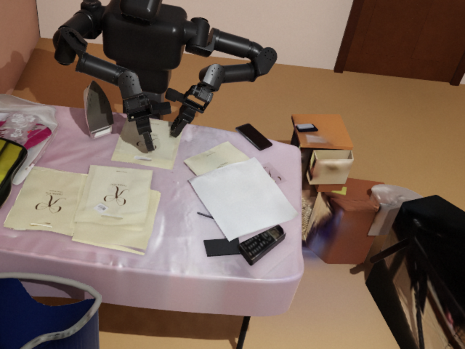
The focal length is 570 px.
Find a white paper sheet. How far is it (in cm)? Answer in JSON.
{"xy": [243, 201], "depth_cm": 224.3}
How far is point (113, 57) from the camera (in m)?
2.43
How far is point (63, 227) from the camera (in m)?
2.04
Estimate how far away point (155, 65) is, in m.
2.43
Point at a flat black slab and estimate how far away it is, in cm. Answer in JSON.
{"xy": [219, 247], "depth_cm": 205.3}
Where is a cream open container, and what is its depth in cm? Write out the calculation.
Position in the image: (328, 166)
Endpoints: (308, 167), (350, 167)
Size in the image = 350 − 308 = 42 px
Real size ≈ 19.9 cm
Depth = focal length × real size / size in the image = 570 × 19.9 / 42 = 270.1 cm
